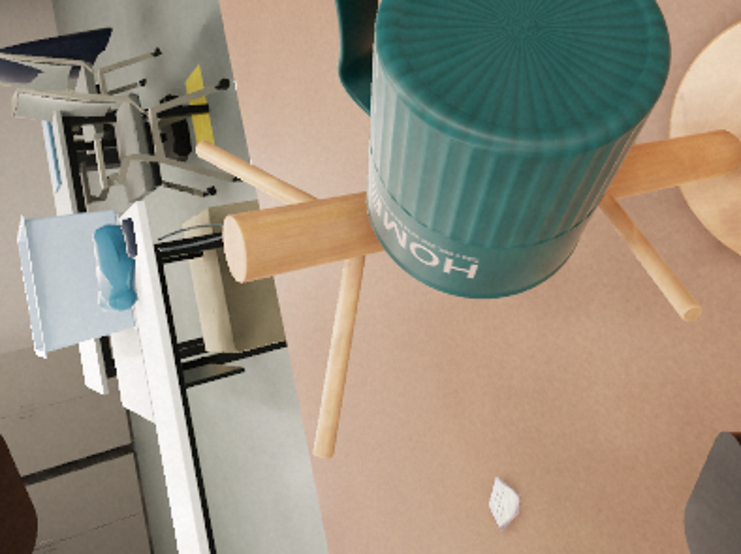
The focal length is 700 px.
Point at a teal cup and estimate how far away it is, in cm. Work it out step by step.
Pixel: (504, 76)
Endpoints: (370, 116), (654, 107)
Apparent size = √((654 - 370)² + (116 - 107)²) = 284 px
Real size ≈ 7.4 cm
Depth = focal length · real size / apparent size = 700 · 7.4 / 284 = 18.2 cm
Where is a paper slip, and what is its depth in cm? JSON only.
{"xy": [504, 506], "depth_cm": 61.1}
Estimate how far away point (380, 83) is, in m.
0.186
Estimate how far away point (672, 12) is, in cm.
41.0
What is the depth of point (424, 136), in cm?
17.7
